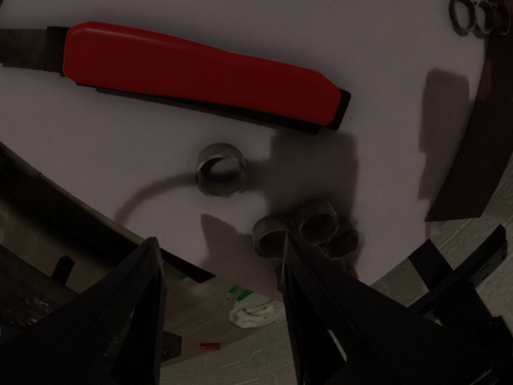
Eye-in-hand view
Could you estimate how far the single ring located at (233, 187) is from the camera?
Options: 8.9cm | 21.2cm | 32.8cm | 13.7cm
-> 13.7cm
The single ring located at (233, 187) — how wide is it in reality?
Options: 2.4cm | 4.4cm | 7.9cm | 1.4cm
-> 2.4cm
